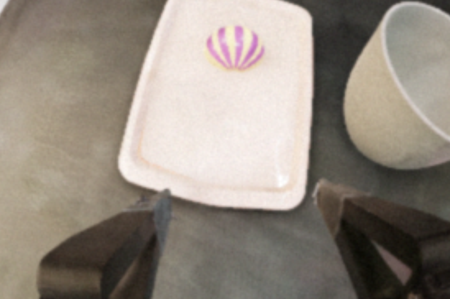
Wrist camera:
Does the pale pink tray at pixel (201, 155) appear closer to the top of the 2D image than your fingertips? yes
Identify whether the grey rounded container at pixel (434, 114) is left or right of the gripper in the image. right
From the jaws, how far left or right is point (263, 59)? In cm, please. 3.5 to the right
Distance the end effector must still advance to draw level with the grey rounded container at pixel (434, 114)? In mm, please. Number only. 121
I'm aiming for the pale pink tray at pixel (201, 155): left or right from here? left
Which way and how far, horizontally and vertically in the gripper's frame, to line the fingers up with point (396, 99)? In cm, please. 10.0 to the right; 3.2 up
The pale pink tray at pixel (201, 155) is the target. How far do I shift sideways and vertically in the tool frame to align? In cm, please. 2.4 to the left; 3.7 down
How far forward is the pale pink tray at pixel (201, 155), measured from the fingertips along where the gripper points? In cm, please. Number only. 10.4
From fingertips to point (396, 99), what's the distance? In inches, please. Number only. 4.5
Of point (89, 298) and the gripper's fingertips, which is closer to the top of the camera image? the gripper's fingertips
